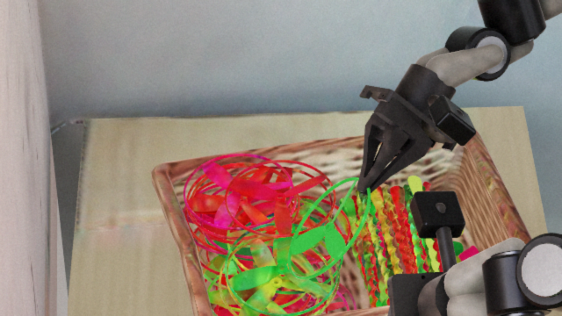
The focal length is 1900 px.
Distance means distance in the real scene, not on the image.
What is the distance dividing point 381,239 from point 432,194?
0.501m

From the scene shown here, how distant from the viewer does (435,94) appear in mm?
2015

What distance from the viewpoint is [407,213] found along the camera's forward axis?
231.2 centimetres

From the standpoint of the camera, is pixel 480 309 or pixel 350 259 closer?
pixel 480 309

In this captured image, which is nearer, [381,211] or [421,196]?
[421,196]

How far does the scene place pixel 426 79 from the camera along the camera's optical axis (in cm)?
201.6

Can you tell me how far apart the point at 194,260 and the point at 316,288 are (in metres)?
0.141

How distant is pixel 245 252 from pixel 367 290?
154mm

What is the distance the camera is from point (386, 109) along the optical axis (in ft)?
6.521

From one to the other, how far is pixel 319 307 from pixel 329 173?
0.717 feet

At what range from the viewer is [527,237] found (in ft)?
7.107

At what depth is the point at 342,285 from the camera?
222.3cm

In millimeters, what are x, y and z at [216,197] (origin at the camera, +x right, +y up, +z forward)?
(-74, -46, 2194)

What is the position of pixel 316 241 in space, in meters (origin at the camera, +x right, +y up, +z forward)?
(0.038, -0.090, 2.046)

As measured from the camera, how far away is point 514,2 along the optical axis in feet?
6.697

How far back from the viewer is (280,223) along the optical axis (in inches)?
84.47

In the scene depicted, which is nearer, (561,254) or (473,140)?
(561,254)
